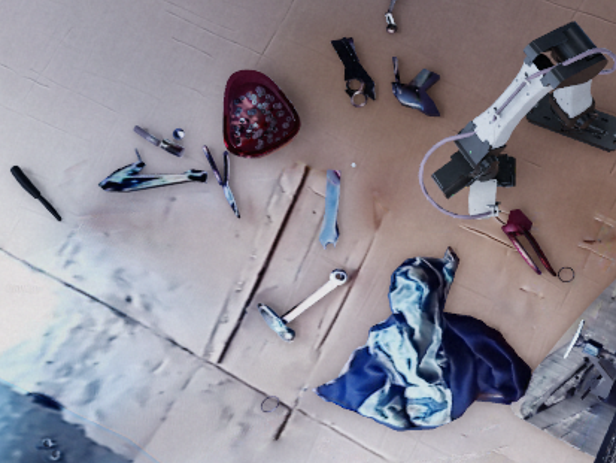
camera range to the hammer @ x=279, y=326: 7.4 feet
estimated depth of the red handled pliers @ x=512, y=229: 7.4 feet
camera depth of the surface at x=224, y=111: 7.8 feet
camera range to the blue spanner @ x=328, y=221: 7.6 feet
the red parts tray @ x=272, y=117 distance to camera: 7.8 feet
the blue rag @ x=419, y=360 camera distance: 7.1 feet
